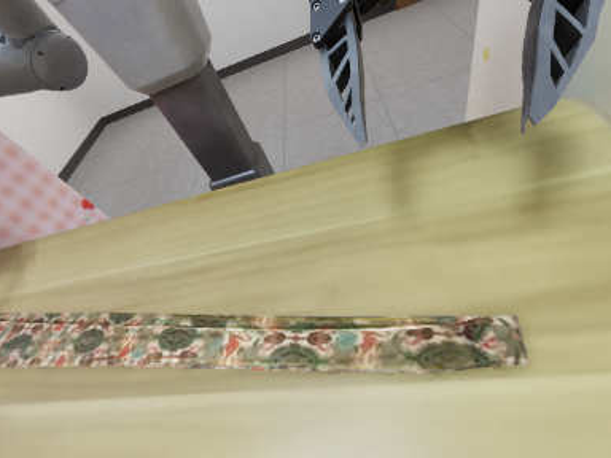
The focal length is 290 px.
Which is nearer in depth, the point at (346, 285) or the point at (334, 398)? Format: JSON
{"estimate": "point at (334, 398)"}
Relative to the camera, is the point at (249, 226) farther off than the point at (470, 296)? Format: JSON
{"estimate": true}
I wonder if the point at (51, 306) is further away from the camera than the point at (385, 331). Format: JSON
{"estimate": true}
i need the depth for the point at (38, 376)
(Unit: centimetres) Format: JSON
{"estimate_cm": 29.4}
